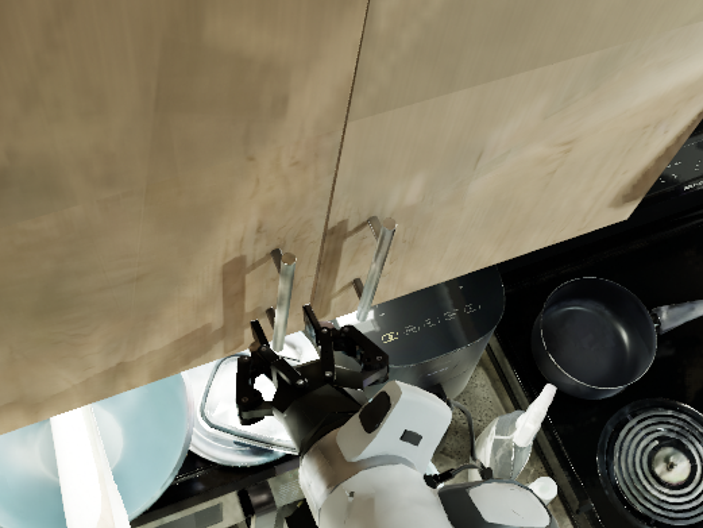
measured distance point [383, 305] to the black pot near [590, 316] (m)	0.5
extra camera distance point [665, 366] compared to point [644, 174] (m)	0.6
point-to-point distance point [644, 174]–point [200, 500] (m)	0.7
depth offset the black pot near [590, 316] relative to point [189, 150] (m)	1.0
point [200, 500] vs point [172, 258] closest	point [172, 258]
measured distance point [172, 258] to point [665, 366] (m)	1.1
